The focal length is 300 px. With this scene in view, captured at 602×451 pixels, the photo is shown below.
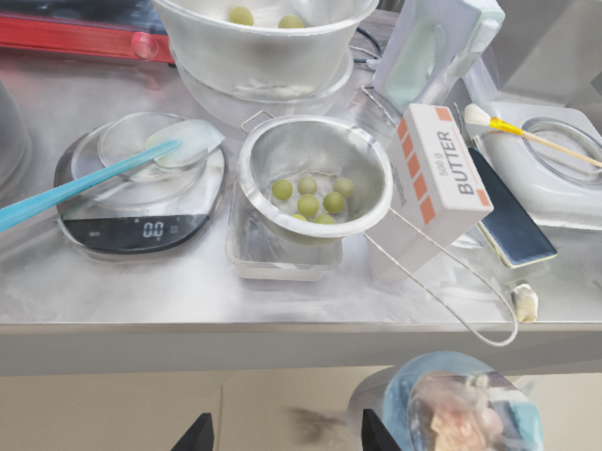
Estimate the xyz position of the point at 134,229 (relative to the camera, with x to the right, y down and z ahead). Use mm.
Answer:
(-164, 4, 292)

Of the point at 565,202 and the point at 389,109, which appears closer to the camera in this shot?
the point at 565,202

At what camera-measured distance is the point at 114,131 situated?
34.6 cm

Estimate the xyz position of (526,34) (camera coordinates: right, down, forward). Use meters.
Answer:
(0.331, -0.281, 0.436)

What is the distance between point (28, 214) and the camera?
26.1 cm

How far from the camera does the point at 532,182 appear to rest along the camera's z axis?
15.15 inches

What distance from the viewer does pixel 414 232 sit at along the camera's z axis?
0.245 metres

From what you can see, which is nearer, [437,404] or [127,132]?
[127,132]

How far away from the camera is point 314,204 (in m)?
0.258

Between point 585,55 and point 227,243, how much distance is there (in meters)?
0.567

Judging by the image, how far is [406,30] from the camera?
0.412 m

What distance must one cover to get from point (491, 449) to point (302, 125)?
692 millimetres

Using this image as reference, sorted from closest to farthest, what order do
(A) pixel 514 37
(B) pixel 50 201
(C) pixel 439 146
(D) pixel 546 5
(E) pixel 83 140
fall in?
(C) pixel 439 146 < (B) pixel 50 201 < (E) pixel 83 140 < (D) pixel 546 5 < (A) pixel 514 37

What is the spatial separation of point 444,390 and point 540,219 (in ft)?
1.338

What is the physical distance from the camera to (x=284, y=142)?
279mm

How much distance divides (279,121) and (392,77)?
28.4 centimetres

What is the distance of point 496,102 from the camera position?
1.541 feet
